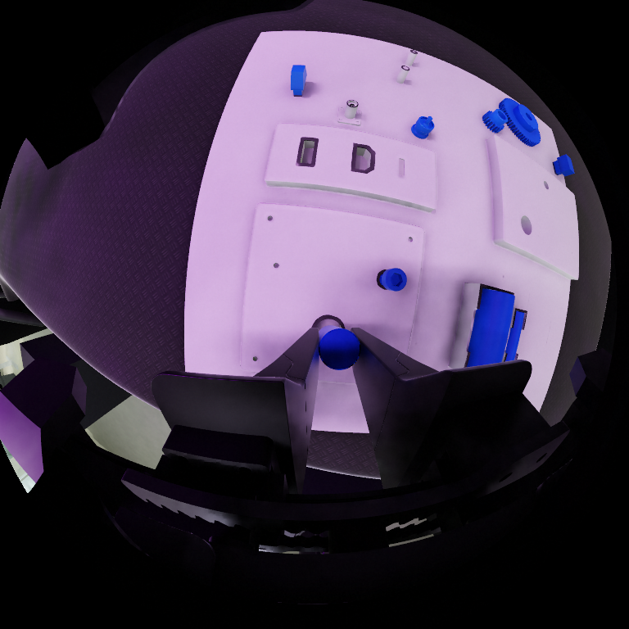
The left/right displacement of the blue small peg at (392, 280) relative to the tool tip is thirty-seven millimetres to the right.
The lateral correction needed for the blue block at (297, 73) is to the left.
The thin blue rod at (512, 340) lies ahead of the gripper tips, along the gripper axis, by twenty-four millimetres.
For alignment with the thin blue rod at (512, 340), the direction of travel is right.
